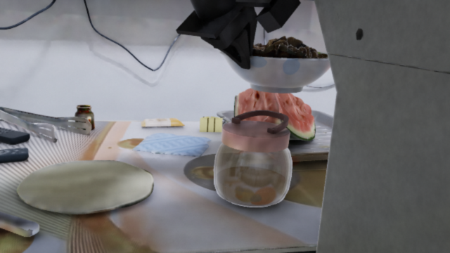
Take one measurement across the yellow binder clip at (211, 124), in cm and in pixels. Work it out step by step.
True span ~ 5.2 cm
Edge pixels: (199, 124), (222, 124)
Apparent span = 222 - 199 = 23 px
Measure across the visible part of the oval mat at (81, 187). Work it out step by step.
True span ~ 18.1 cm
Edge pixels: (17, 187), (153, 187)
Apparent span = 153 - 17 = 136 px
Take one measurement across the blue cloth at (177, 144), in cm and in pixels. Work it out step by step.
True span ~ 13.5 cm
Edge pixels: (140, 142), (208, 146)
Apparent span = sqrt((208 - 140)**2 + (146 - 142)**2) = 68 px
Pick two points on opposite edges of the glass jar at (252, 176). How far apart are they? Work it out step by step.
True span ~ 10.5 cm
Edge pixels: (213, 173), (291, 179)
Apparent span = sqrt((291 - 213)**2 + (179 - 173)**2) = 78 px
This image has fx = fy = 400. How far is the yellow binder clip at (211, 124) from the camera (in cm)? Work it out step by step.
Distance from the camera = focal length * true span / apparent span = 400 * 5.2 / 23 = 90.4 cm
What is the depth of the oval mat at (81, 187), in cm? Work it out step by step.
Distance from the camera = focal length * true span / apparent span = 400 * 18.1 / 136 = 53.2 cm
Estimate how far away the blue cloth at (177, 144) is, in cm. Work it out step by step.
Distance from the camera = focal length * true span / apparent span = 400 * 13.5 / 68 = 79.4 cm
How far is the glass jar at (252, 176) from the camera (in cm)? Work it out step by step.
Distance from the camera = focal length * true span / apparent span = 400 * 10.5 / 78 = 53.8 cm
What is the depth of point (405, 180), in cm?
21.6
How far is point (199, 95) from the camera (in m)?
1.133
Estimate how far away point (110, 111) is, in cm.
108.3
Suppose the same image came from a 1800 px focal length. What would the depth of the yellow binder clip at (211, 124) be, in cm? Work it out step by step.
Distance from the camera = focal length * true span / apparent span = 1800 * 5.2 / 23 = 407.0 cm
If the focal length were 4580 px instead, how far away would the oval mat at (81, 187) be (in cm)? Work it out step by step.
Distance from the camera = focal length * true span / apparent span = 4580 * 18.1 / 136 = 609.5 cm
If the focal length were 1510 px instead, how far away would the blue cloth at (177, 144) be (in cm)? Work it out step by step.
Distance from the camera = focal length * true span / apparent span = 1510 * 13.5 / 68 = 299.8 cm
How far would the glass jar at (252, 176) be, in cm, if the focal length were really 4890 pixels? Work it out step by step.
Distance from the camera = focal length * true span / apparent span = 4890 * 10.5 / 78 = 658.3 cm
